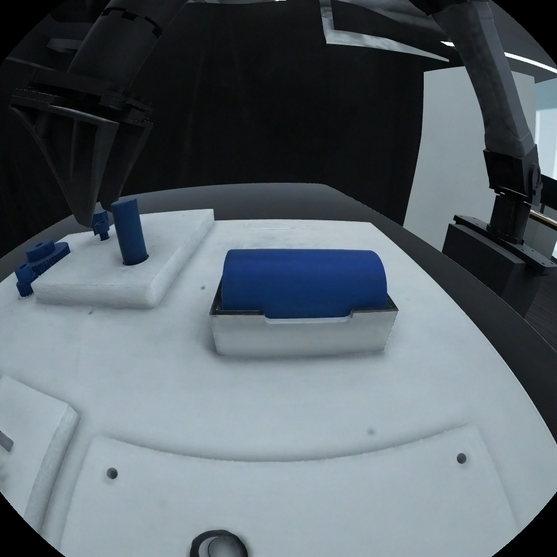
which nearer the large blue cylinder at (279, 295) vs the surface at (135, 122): The large blue cylinder at (279, 295)
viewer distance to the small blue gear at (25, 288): 10.9 cm
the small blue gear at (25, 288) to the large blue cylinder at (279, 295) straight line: 19.1 cm
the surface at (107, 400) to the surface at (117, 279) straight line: 6.6 cm
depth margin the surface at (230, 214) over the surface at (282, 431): 22.5 cm
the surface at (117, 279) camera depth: 10.8 cm
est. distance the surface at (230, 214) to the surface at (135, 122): 16.8 cm
